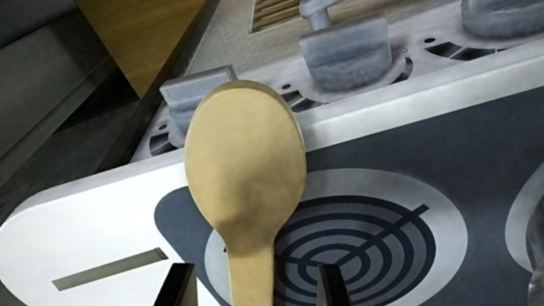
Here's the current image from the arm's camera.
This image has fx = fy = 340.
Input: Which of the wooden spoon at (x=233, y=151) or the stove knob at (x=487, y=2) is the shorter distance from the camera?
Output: The wooden spoon
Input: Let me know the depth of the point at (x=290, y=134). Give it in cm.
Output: 10.3 centimetres
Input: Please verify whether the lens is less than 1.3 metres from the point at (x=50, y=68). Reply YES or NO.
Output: YES
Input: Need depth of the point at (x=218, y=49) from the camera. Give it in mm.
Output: 266 millimetres
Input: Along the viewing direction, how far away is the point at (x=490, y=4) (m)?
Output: 0.136 metres
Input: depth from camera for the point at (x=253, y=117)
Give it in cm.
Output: 9.9 centimetres
